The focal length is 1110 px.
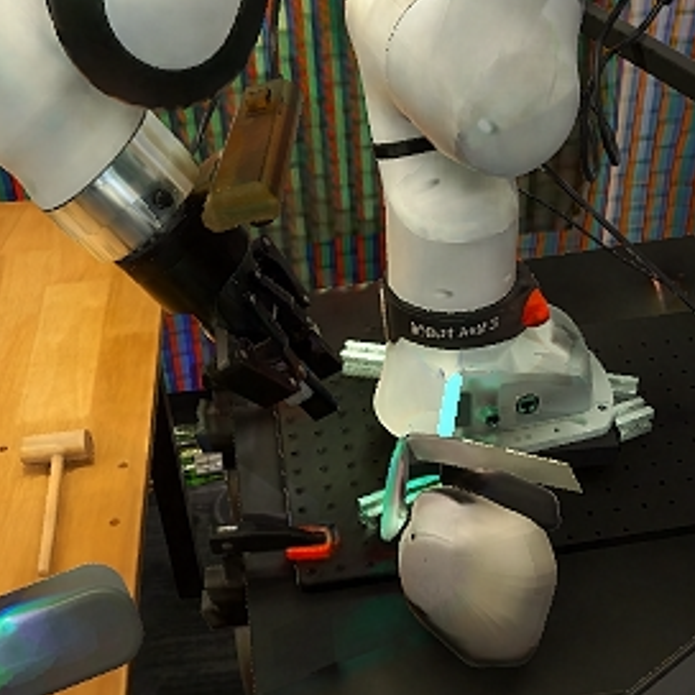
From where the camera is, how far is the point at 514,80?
0.741 meters

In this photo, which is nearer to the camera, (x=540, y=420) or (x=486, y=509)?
(x=486, y=509)

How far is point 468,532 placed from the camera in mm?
787

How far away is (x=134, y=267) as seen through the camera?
689mm

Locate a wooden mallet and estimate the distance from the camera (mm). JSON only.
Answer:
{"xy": [57, 443], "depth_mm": 1120}

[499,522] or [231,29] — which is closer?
[231,29]

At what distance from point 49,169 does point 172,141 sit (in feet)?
0.248

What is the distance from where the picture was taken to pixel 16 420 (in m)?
1.199

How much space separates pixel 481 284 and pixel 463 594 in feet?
0.862

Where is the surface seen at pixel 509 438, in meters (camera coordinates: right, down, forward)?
(0.146, 0.081, 0.991)

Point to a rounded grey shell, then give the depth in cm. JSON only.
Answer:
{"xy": [476, 519], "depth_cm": 79.1}

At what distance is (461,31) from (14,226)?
92.3 cm

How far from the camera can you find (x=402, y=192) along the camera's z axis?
2.936ft

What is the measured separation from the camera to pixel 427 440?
81.4cm

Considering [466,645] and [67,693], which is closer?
[466,645]

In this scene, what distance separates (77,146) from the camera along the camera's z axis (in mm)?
639

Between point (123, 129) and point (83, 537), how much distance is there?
0.521 meters

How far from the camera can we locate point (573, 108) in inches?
30.39

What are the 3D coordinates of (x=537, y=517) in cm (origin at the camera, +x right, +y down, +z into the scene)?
(14.1, 12.6, 81.1)
